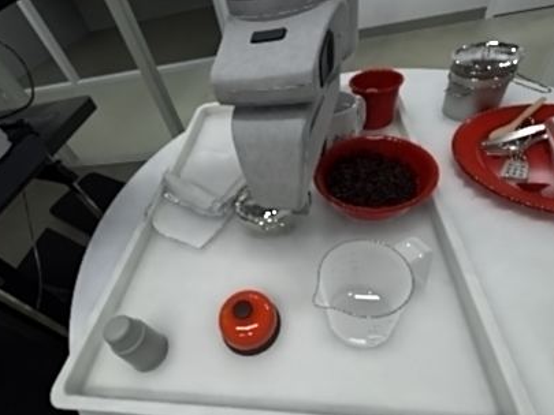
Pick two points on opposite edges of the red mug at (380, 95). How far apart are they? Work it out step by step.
Real span ≈ 10.9 cm
Opposite edges: (373, 69), (389, 125)
Apparent span = √((389 − 373)² + (125 − 69)²) = 58 px
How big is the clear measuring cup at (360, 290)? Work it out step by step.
Real span ≈ 10.4 cm
Opposite edges: (332, 330), (391, 247)
Apparent span = √((391 − 332)² + (330 − 247)²) = 102 px
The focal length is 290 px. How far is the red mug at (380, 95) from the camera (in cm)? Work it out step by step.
Distance from the camera = focal length × real span ÷ apparent span = 290 × 10.9 ÷ 58 = 54.5 cm
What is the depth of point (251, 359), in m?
0.318
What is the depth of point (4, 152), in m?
0.374
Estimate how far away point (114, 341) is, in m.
0.285
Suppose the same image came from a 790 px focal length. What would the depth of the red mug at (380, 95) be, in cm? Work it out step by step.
Distance from the camera = focal length × real span ÷ apparent span = 790 × 10.9 ÷ 58 = 148.5 cm
